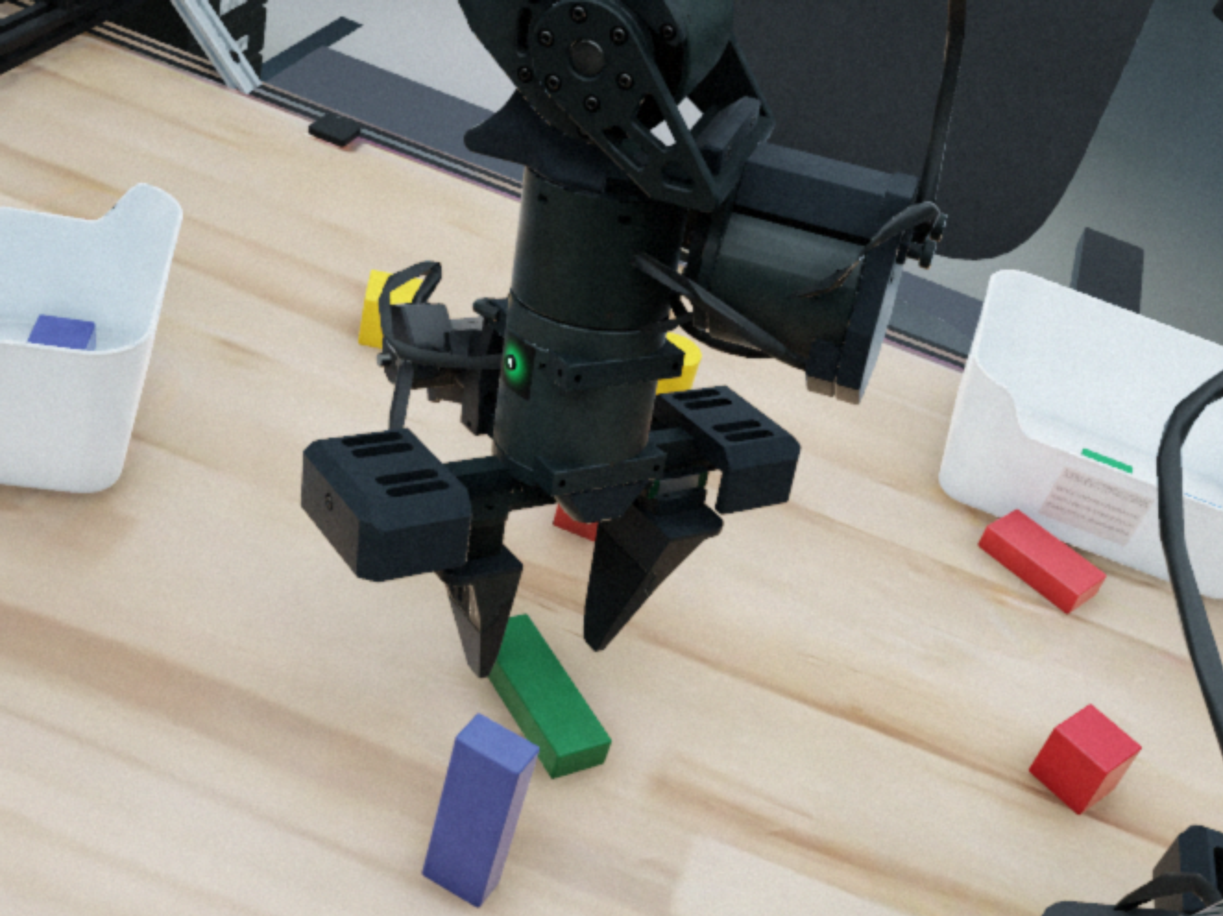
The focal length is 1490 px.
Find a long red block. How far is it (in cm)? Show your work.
Position in the image: (1046, 578)
Opposite edges: (990, 523), (1091, 598)
Size in pixels = sqrt((1091 - 990)**2 + (598 - 523)**2) = 126 px
Actual size ~ 6.4 cm
Depth = focal length * actual size / size in pixels = 1490 * 6.4 / 126 = 75.7 cm
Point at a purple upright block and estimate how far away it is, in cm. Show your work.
Position in the image: (492, 815)
Opposite edges: (440, 799), (516, 822)
Size in pixels = sqrt((516 - 440)**2 + (822 - 799)**2) = 79 px
Actual size ~ 2.8 cm
Depth = focal length * actual size / size in pixels = 1490 * 2.8 / 79 = 52.8 cm
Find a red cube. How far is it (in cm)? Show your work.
Position in the image: (1101, 758)
Opposite edges: (1053, 793), (1114, 724)
Size in pixels = sqrt((1114 - 1053)**2 + (793 - 724)**2) = 92 px
Actual size ~ 4.1 cm
Depth = focal length * actual size / size in pixels = 1490 * 4.1 / 92 = 66.4 cm
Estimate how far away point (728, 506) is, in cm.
57.7
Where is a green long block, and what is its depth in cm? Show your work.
Position in the image: (573, 741)
Opposite edges: (513, 719), (572, 680)
Size in pixels = sqrt((572 - 513)**2 + (719 - 680)**2) = 71 px
Actual size ~ 2.9 cm
Depth = focal length * actual size / size in pixels = 1490 * 2.9 / 71 = 60.9 cm
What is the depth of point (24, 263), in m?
0.69
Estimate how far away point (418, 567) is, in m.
0.50
